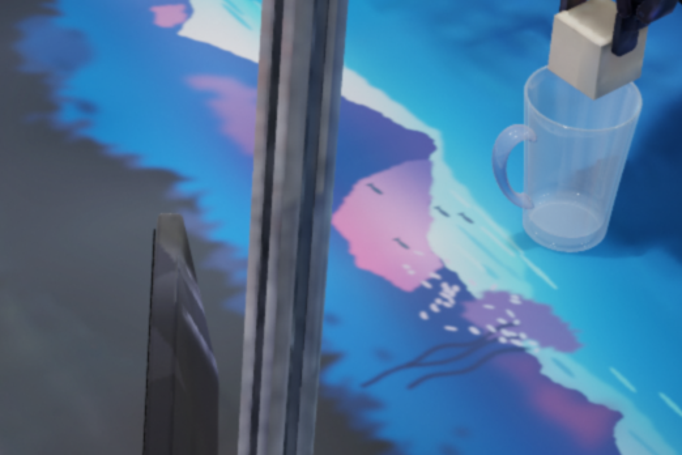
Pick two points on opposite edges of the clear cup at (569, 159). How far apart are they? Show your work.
Physical size: about 10.4 cm
Endpoints: (496, 138), (621, 174)
Size in pixels = sqrt((621 - 496)^2 + (174 - 138)^2) = 130 px
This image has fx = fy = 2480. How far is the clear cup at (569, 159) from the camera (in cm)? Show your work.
Distance = focal length * physical size / size in pixels = 2480 * 10.4 / 130 = 198.4 cm
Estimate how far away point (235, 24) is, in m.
2.161
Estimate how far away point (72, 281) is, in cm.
187.2
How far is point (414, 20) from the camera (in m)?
2.187
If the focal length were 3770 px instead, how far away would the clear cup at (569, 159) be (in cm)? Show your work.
Distance = focal length * physical size / size in pixels = 3770 * 10.4 / 130 = 301.6 cm
